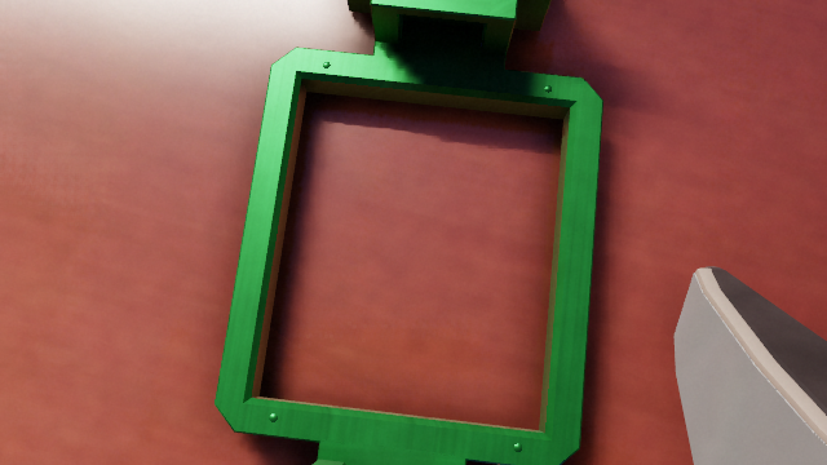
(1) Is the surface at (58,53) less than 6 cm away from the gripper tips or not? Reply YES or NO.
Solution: NO.
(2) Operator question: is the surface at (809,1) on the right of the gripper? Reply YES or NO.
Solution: YES.
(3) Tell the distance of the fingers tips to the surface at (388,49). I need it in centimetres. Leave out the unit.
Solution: 6.1
